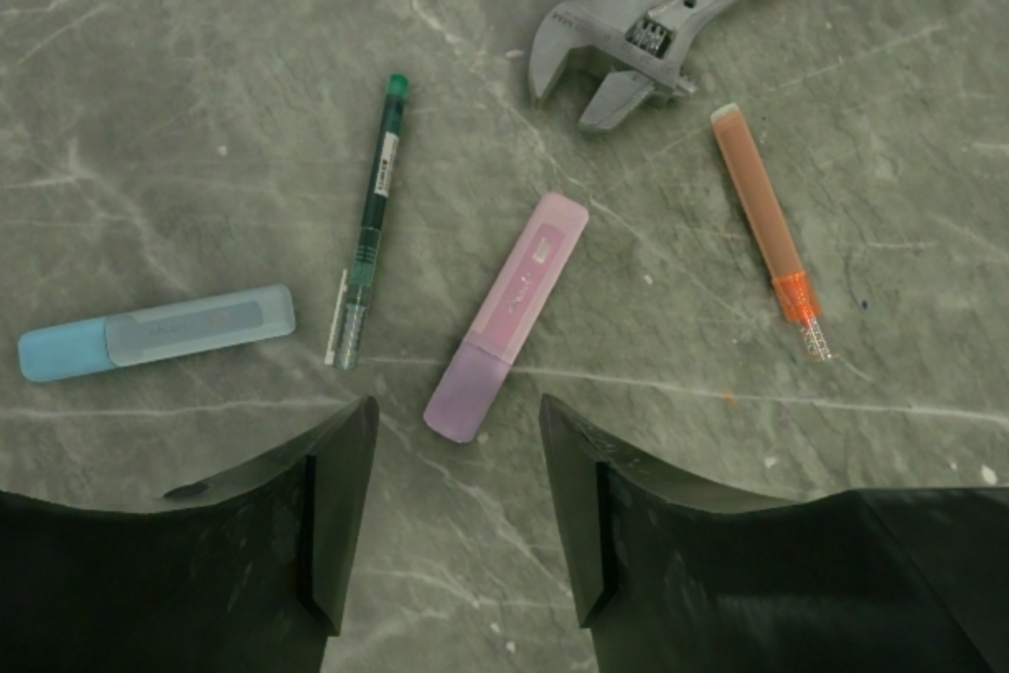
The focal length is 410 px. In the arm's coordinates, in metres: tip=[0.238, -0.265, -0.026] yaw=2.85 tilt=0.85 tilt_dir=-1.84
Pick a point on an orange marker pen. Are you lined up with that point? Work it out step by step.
Orange marker pen: at (767, 215)
Spot straight below the gripper: (462, 382)
Error right in the image ~ 0.138 m
Error up in the image ~ 0.071 m
Image right, in the arm's axes = (cos(yaw), sin(yaw)) = (cos(2.85), sin(2.85)) = (-0.958, 0.287)
Image up, in the arm's axes = (-sin(yaw), cos(yaw)) = (-0.287, -0.958)
Move = error right * image right + error up * image up = 0.138 * (-0.958, 0.287) + 0.071 * (-0.287, -0.958) = (-0.153, -0.028) m
Goal = tip + move = (0.238, -0.265) + (-0.153, -0.028) = (0.085, -0.293) m
Length of the move = sqrt((-0.153)**2 + (-0.028)**2) = 0.156 m
Lined up (within 0.02 m)? 0.156 >= 0.02, so no
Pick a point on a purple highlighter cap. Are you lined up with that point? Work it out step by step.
Purple highlighter cap: at (469, 398)
Spot straight below the gripper: (462, 382)
Error right in the image ~ 0.003 m
Error up in the image ~ -0.006 m
Image right, in the arm's axes = (cos(yaw), sin(yaw)) = (cos(2.85), sin(2.85)) = (-0.958, 0.287)
Image up, in the arm's axes = (-sin(yaw), cos(yaw)) = (-0.287, -0.958)
Move = error right * image right + error up * image up = 0.003 * (-0.958, 0.287) + (-0.006) * (-0.287, -0.958) = (-0.001, 0.007) m
Goal = tip + move = (0.238, -0.265) + (-0.001, 0.007) = (0.237, -0.258) m
Length of the move = sqrt((-0.001)**2 + 0.007**2) = 0.007 m
Lined up (within 0.02 m)? 0.007 < 0.02, so yes
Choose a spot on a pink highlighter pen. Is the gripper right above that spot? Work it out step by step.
Pink highlighter pen: at (515, 312)
Spot straight below the gripper: (462, 382)
Error right in the image ~ 0.024 m
Error up in the image ~ 0.029 m
Image right, in the arm's axes = (cos(yaw), sin(yaw)) = (cos(2.85), sin(2.85)) = (-0.958, 0.287)
Image up, in the arm's axes = (-sin(yaw), cos(yaw)) = (-0.287, -0.958)
Move = error right * image right + error up * image up = 0.024 * (-0.958, 0.287) + 0.029 * (-0.287, -0.958) = (-0.031, -0.021) m
Goal = tip + move = (0.238, -0.265) + (-0.031, -0.021) = (0.207, -0.286) m
Length of the move = sqrt((-0.031)**2 + (-0.021)**2) = 0.037 m
Lined up (within 0.02 m)? 0.037 >= 0.02, so no
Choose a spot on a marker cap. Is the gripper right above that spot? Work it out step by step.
Marker cap: at (823, 348)
Spot straight below the gripper: (462, 382)
Error right in the image ~ 0.156 m
Error up in the image ~ 0.011 m
Image right, in the arm's axes = (cos(yaw), sin(yaw)) = (cos(2.85), sin(2.85)) = (-0.958, 0.287)
Image up, in the arm's axes = (-sin(yaw), cos(yaw)) = (-0.287, -0.958)
Move = error right * image right + error up * image up = 0.156 * (-0.958, 0.287) + 0.011 * (-0.287, -0.958) = (-0.153, 0.034) m
Goal = tip + move = (0.238, -0.265) + (-0.153, 0.034) = (0.085, -0.231) m
Length of the move = sqrt((-0.153)**2 + 0.034**2) = 0.157 m
Lined up (within 0.02 m)? 0.157 >= 0.02, so no
